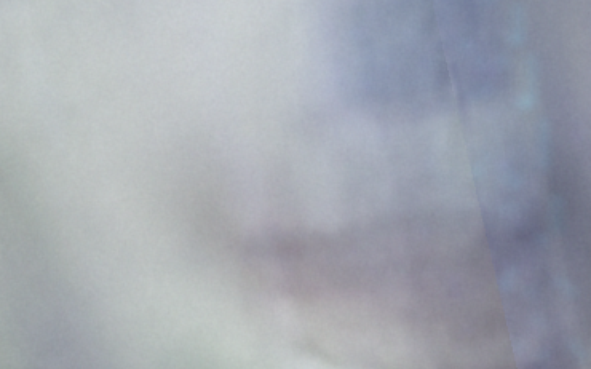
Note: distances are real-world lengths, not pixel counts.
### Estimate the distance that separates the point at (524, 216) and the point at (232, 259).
4.1 cm.

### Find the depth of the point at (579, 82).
10.6 cm.

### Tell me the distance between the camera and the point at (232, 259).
10.1 cm.

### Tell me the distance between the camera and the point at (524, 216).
8.4 cm.

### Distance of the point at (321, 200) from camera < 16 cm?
Yes.

